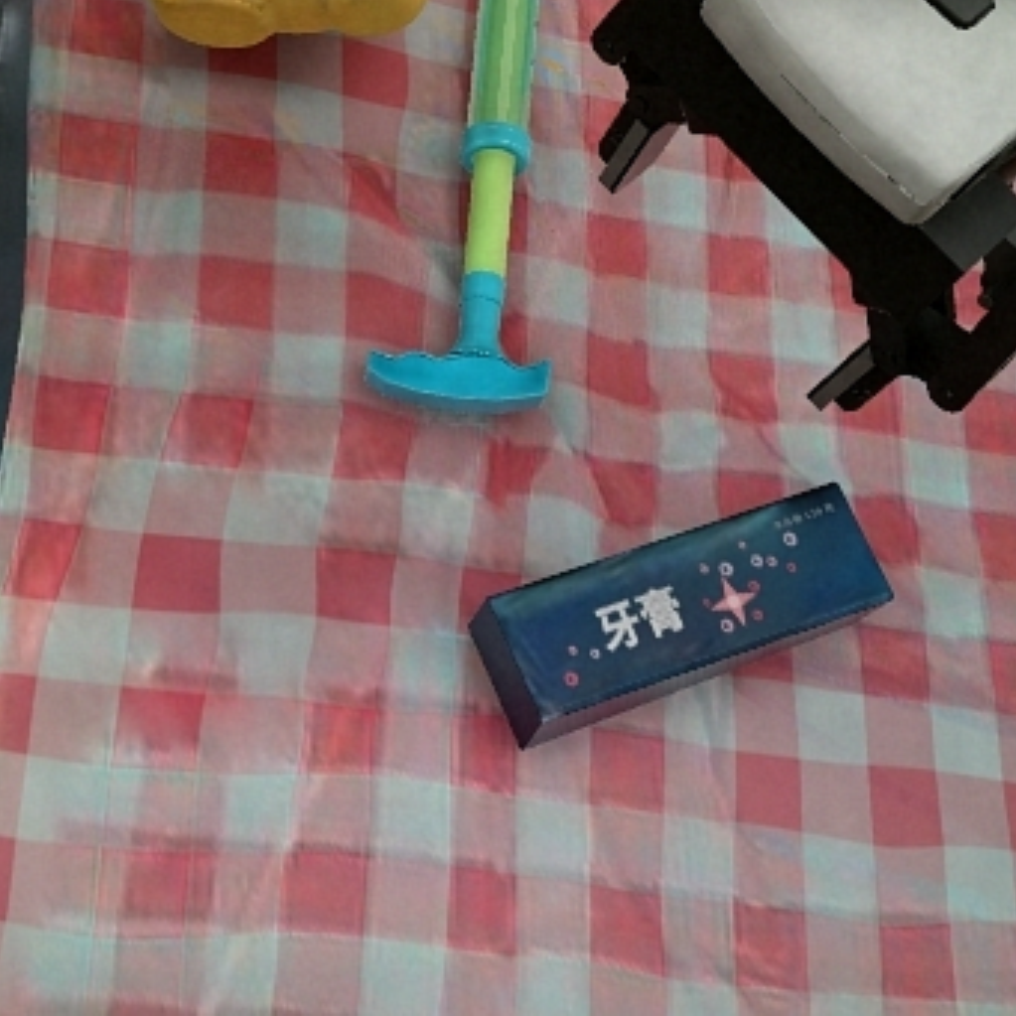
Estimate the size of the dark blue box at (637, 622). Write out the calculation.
True span ≈ 16.5 cm
Endpoints: (491, 679), (864, 536)
Apparent span = √((864 - 491)² + (679 - 536)²) = 399 px
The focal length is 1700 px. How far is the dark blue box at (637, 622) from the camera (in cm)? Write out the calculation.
Depth = focal length × true span / apparent span = 1700 × 16.5 / 399 = 70.3 cm
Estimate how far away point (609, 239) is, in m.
0.757
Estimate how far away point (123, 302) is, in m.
0.689
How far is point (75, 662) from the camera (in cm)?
63.1
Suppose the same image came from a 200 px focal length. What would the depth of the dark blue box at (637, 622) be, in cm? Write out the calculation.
Depth = focal length × true span / apparent span = 200 × 16.5 / 399 = 8.3 cm
